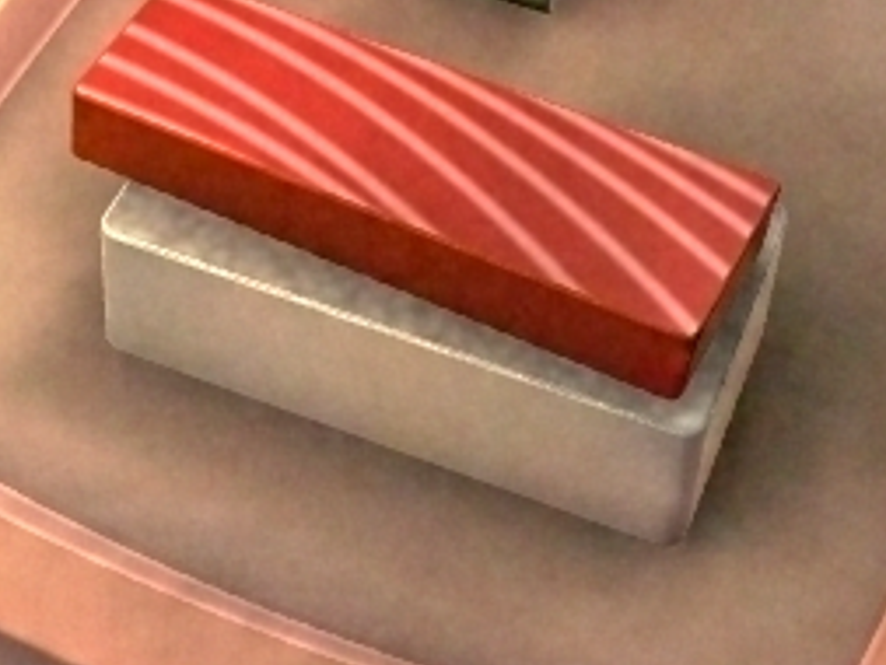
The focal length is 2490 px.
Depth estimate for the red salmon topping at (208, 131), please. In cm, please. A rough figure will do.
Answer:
27 cm.
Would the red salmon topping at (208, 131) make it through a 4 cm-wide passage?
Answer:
Yes.
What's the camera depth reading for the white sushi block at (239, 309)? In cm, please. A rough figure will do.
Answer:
28 cm.
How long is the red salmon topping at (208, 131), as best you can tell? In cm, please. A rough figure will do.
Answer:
8 cm.
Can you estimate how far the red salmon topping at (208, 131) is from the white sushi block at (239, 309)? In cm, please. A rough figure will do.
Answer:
2 cm.
